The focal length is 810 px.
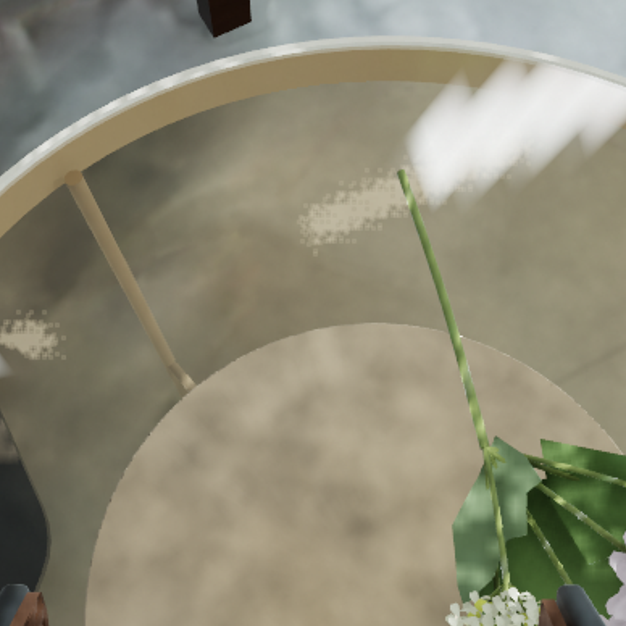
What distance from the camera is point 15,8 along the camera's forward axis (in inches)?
43.06

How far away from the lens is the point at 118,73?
105.5 cm

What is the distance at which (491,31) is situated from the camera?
3.561ft

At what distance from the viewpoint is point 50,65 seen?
3.475 ft

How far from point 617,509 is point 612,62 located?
87.2cm

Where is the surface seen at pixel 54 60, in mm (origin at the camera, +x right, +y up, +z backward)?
(-333, 322, -1062)

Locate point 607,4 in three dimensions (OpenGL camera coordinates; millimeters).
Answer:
(388, 404, -1104)

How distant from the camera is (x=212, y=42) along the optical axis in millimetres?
1075

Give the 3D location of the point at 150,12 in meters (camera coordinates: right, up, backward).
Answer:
(-0.213, 0.393, -1.093)

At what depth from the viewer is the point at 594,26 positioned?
1.090 m

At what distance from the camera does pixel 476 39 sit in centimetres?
108.0

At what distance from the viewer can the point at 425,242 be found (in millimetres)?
417

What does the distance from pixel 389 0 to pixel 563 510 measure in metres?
0.906

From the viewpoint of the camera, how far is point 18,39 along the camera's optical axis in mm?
1075
